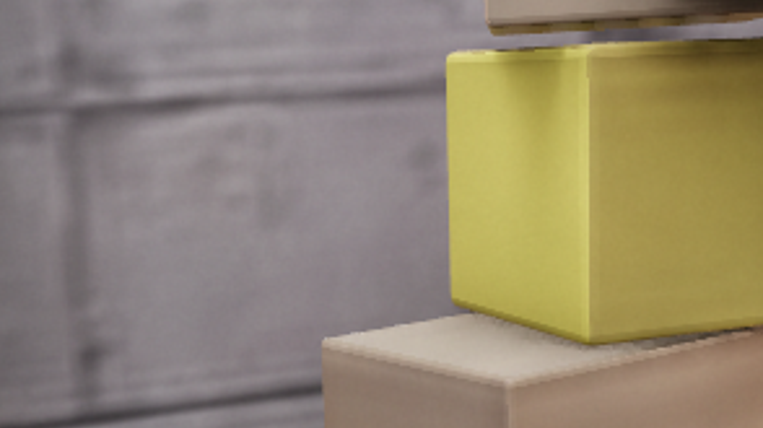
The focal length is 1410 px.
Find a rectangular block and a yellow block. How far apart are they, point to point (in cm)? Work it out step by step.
Rectangular block: at (489, 400), depth ≈ 12.7 cm
Yellow block: at (590, 133), depth ≈ 13.1 cm
Offset in the image plane ≈ 2.7 cm
Depth offset = 13.1 − 12.7 = 0.4 cm
Total distance = √(offset in the image plane² + depth offset²) = √(2.7² + 0.4²) = 2.7 cm
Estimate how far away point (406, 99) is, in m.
0.247
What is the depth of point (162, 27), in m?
0.228
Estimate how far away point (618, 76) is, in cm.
13.1
